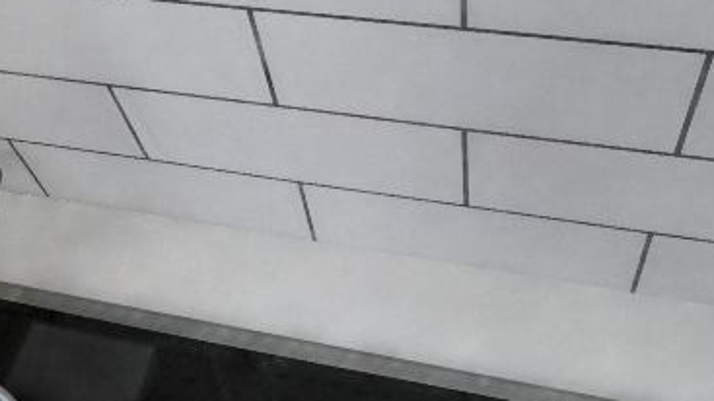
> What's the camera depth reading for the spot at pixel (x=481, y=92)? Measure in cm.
about 22.4 cm
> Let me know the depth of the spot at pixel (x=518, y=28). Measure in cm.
about 20.2 cm
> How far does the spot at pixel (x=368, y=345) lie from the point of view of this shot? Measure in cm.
about 29.0 cm
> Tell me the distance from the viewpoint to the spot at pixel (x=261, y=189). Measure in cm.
about 28.9 cm
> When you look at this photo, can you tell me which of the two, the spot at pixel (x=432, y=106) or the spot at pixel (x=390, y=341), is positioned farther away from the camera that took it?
the spot at pixel (x=390, y=341)
